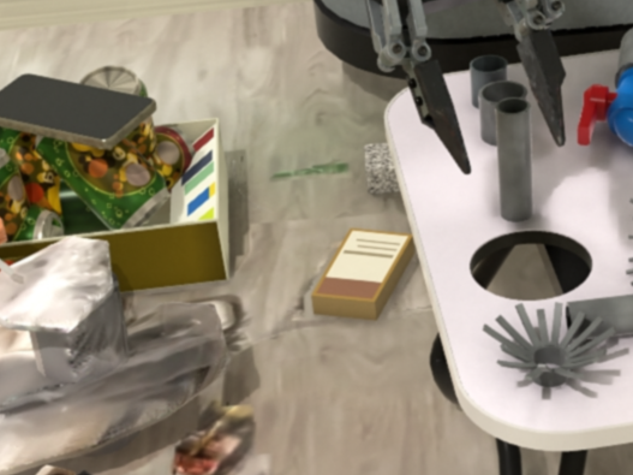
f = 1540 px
Quick one: depth of the clear bag at pixel <19, 402> (inches)?
approximately 45.0 in
For my depth test, please say which of the spot at <63, 259> and the plain short gray pipe at pixel <511, 110> is the farther object.
the spot at <63, 259>
What's farther from the viewpoint: the spot at <368, 278> or the spot at <354, 48>?
the spot at <354, 48>
Please tell me the depth of the spot at <220, 336> as seen from the camera. [inches]
approximately 47.1 in
